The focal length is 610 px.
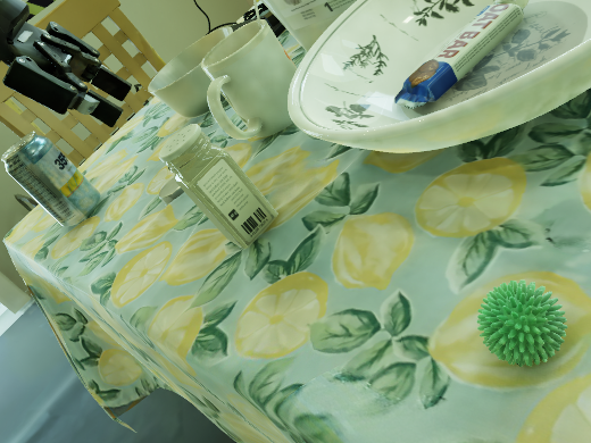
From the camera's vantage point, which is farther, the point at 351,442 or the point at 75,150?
the point at 75,150

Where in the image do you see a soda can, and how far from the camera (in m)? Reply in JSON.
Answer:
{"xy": [28, 163], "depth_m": 0.759}

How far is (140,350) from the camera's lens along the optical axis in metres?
0.661

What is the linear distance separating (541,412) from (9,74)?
0.504m

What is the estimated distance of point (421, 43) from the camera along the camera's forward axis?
574mm

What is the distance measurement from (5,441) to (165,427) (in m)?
0.774

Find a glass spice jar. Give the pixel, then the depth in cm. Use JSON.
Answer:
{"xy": [221, 173], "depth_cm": 48.0}

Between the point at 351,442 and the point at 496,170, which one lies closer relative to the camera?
the point at 351,442

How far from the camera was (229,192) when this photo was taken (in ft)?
1.597

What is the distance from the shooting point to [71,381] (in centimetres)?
209.3

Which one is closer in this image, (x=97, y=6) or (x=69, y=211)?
(x=69, y=211)

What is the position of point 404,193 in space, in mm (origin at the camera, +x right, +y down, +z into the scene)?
(80, -20, 446)

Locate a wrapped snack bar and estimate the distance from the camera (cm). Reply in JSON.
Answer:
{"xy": [476, 46], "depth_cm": 48.6}

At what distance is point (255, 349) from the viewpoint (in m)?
0.405

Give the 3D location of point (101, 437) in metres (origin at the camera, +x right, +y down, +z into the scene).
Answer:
(-0.552, 0.617, 1.765)

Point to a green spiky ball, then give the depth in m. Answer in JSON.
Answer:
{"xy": [508, 333], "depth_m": 0.269}

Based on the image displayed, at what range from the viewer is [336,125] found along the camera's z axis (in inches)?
19.17

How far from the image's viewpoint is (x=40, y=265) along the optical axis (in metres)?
0.795

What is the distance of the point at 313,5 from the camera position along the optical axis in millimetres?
690

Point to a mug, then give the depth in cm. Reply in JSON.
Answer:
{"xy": [251, 74], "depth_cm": 61.5}

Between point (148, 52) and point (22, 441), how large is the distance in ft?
4.349

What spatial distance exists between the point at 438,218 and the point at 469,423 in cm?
15.4
